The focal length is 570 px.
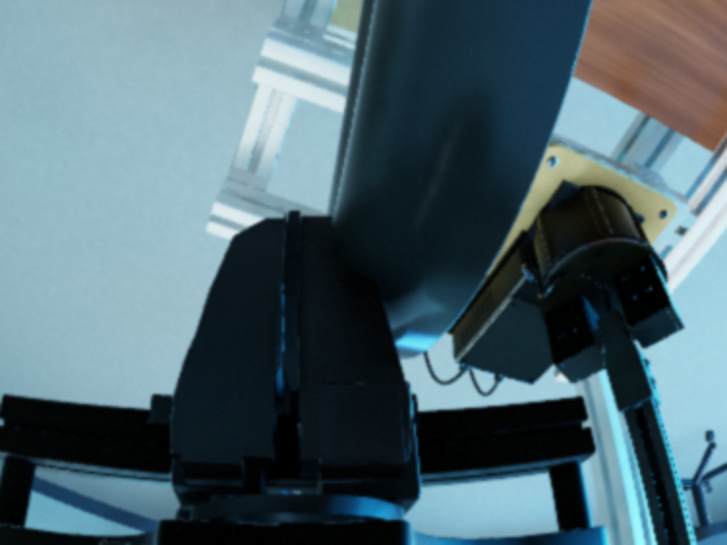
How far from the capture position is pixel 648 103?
16.48 inches

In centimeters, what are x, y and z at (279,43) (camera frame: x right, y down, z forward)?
(-5.6, -15.7, 36.2)

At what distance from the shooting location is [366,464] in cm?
7.4

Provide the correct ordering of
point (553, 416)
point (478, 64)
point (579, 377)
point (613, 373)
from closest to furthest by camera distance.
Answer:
point (478, 64) < point (553, 416) < point (613, 373) < point (579, 377)

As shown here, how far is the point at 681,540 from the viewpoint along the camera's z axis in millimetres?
263

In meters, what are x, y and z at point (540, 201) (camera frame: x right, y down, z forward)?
(0.140, -0.052, 0.429)

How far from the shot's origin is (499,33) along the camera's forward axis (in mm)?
60

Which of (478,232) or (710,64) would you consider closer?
(478,232)

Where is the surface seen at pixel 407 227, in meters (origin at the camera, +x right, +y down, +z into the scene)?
(0.006, -0.007, 0.082)

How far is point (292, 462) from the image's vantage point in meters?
0.082

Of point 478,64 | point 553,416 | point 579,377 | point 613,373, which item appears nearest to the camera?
point 478,64

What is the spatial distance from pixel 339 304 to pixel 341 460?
27 millimetres

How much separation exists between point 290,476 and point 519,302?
15.22 inches

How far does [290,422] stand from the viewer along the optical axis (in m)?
0.086

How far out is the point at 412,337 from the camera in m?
0.110

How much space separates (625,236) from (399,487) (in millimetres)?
342

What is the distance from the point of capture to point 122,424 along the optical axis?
0.082 metres

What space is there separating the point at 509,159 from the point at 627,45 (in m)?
0.400

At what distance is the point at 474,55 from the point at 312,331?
47 millimetres

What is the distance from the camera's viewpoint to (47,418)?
80 mm

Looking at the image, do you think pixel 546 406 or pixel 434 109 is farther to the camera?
pixel 546 406

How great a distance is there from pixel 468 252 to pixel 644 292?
12.35 inches

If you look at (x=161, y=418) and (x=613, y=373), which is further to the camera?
(x=613, y=373)
